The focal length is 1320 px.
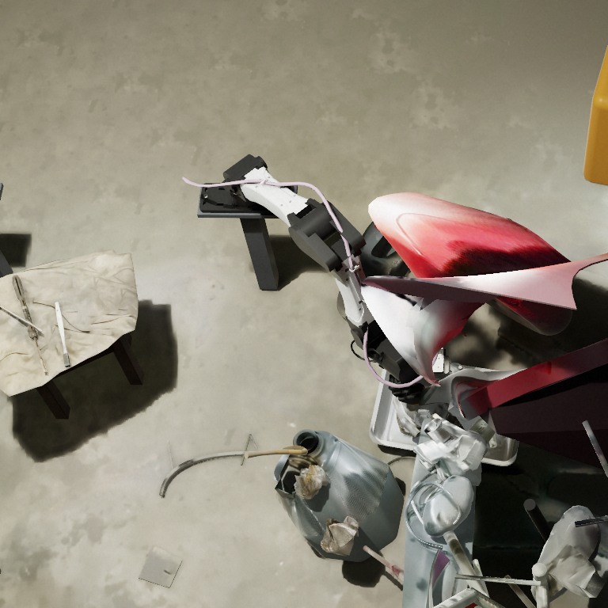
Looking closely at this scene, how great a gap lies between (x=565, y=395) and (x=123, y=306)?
0.96 metres

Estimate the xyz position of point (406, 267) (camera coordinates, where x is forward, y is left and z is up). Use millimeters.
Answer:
(3108, -241, 85)

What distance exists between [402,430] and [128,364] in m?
0.63

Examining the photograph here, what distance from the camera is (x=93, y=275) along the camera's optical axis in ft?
9.27

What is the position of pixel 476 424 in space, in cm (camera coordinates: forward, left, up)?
(286.7, -37.4, -26.2)

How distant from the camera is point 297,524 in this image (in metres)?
2.75

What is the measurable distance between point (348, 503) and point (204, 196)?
2.354 ft

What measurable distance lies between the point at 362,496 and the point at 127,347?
24.53 inches

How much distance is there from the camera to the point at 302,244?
252.2 centimetres

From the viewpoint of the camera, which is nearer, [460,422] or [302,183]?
[302,183]

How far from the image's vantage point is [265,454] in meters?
2.61

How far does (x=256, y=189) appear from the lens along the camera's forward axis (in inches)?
103.86

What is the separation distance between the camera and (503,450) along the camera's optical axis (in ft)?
9.45

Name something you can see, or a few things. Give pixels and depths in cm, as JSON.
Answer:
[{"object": "thin curved strip", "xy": [185, 464], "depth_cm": 293.3}, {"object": "grey square", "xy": [157, 570], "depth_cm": 283.5}, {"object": "grey plastic container", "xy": [344, 517], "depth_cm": 272.2}]

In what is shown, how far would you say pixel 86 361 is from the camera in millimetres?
2891

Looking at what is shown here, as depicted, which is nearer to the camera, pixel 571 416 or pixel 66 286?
pixel 571 416

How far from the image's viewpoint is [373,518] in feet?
9.02

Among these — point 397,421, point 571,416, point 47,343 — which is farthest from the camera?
point 397,421
